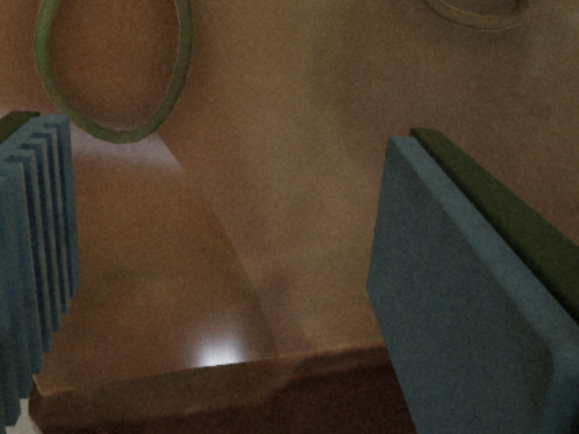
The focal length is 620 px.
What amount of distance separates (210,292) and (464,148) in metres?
0.07

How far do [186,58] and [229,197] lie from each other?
3.2 centimetres

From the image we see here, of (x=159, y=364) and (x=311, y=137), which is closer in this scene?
(x=311, y=137)

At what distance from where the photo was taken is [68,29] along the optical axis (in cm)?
12.0

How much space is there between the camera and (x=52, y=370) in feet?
0.50

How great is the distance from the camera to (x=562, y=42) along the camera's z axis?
0.13 metres

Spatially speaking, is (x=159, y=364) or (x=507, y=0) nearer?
(x=507, y=0)

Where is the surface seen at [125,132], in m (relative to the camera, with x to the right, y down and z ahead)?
(-0.034, -0.017, 0.125)

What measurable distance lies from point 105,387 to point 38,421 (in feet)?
0.06

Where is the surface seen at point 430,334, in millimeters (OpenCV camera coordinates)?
(13, 11, 60)

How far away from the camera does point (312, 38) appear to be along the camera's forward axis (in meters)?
0.12

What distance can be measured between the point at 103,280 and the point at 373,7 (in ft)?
0.28

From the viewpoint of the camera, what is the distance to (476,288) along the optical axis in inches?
1.95

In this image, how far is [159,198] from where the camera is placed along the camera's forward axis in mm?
136

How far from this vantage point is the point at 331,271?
0.482 feet

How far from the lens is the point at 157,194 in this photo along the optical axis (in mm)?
135

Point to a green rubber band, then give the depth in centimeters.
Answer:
[185,57], 11.9 centimeters
